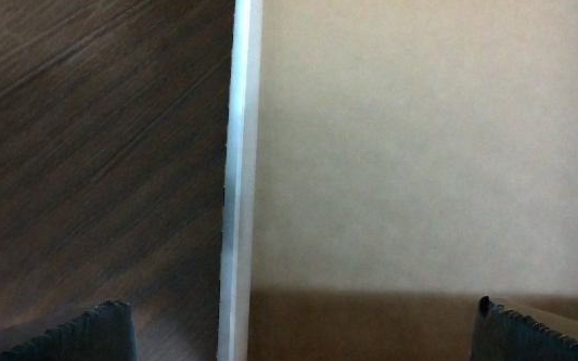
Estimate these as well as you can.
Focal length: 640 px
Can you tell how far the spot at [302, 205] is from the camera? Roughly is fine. Its depth is about 0.22 metres.
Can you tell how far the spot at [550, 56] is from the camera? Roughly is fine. Its depth is about 0.23 metres.
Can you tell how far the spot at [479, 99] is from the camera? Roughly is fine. Its depth is about 0.23 metres.
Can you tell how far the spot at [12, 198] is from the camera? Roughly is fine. Its depth is about 0.22 metres.
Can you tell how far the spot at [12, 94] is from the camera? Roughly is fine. Its depth is about 0.22 metres.
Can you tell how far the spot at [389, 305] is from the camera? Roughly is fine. Its depth is about 0.21 metres.
